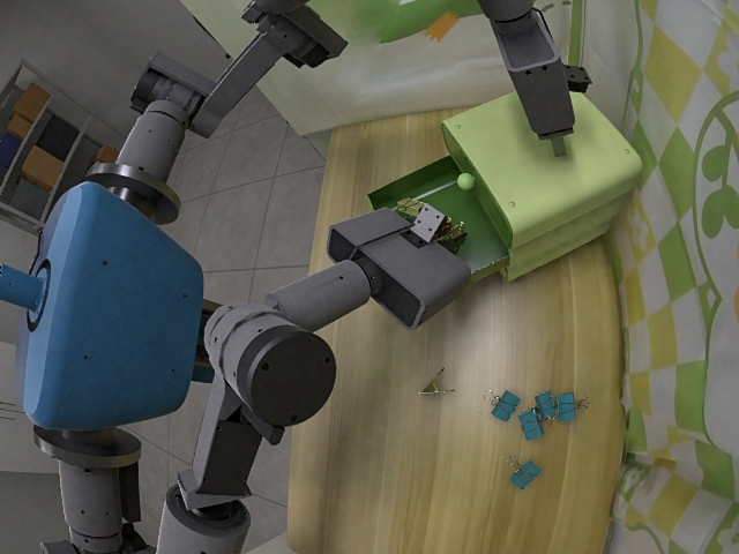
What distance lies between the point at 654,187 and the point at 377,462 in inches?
22.84

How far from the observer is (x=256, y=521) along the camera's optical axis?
1.261 m

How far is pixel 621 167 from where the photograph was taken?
289 mm

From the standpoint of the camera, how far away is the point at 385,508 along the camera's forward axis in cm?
46.8

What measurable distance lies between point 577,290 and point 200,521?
0.580 metres

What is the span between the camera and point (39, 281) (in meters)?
0.240

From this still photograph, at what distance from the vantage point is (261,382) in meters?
0.158

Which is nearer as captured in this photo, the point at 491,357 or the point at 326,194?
the point at 491,357

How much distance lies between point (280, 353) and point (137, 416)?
0.334 metres

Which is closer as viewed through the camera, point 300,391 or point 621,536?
point 300,391

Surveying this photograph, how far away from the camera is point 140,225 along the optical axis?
341mm

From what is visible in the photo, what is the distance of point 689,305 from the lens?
0.216m

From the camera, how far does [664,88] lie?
7.34 inches

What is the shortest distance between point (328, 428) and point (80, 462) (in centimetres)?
42.1

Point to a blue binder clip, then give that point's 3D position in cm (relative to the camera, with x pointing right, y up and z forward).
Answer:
(566, 402), at (30.3, -19.3, 41.2)

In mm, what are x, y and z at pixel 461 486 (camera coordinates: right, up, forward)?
(150, -342, 440)

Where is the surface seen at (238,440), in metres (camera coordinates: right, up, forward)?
(-0.090, -0.113, 0.192)

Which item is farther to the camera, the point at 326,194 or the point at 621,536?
the point at 326,194
